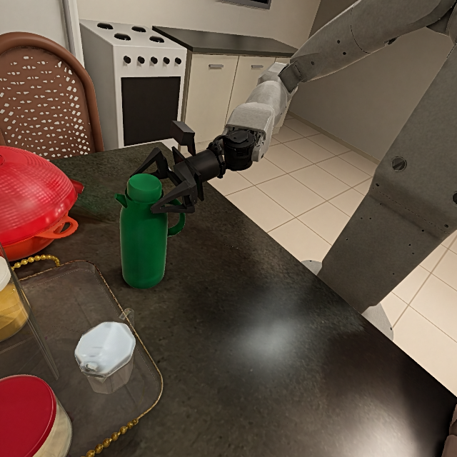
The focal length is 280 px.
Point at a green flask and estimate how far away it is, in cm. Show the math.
Location: (143, 233)
Endpoints: (120, 240), (177, 234)
Apparent span = √((177 - 120)² + (240 - 234)²) = 57 px
True span ≈ 11.5 cm
Distance = focal length · true span / apparent span = 280 · 11.5 / 57 = 56.5 cm
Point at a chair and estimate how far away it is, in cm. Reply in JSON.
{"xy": [54, 53], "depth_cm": 82.3}
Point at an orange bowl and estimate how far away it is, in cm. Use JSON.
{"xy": [11, 255], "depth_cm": 55.6}
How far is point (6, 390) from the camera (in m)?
0.335
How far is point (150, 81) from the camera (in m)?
1.843
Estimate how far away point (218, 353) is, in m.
0.568
